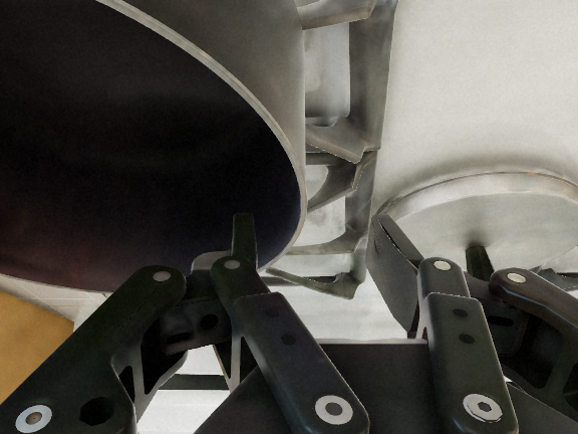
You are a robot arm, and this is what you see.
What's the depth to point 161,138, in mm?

about 258 mm

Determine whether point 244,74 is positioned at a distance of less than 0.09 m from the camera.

no

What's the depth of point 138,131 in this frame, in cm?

about 25.4 cm

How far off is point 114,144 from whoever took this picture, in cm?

about 26.4 cm

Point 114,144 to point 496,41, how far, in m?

about 0.210 m

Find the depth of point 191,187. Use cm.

about 26.4 cm

